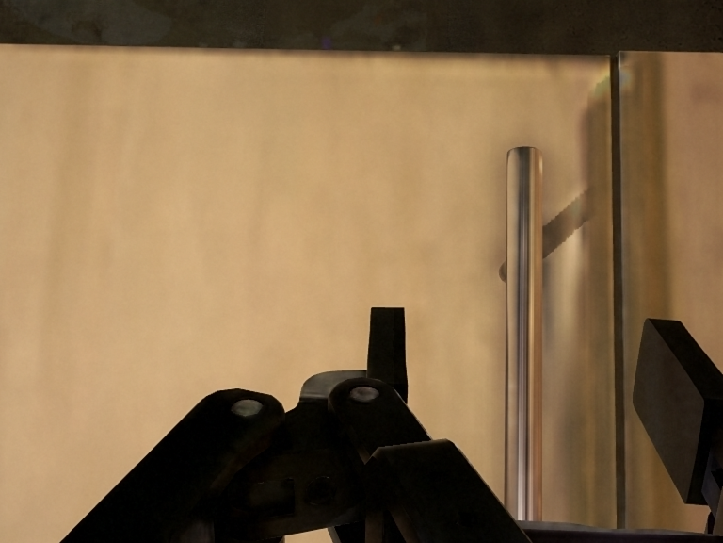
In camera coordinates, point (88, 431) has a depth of 0.286 m.
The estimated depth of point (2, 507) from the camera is 0.283 m.
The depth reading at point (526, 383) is 0.246 m.
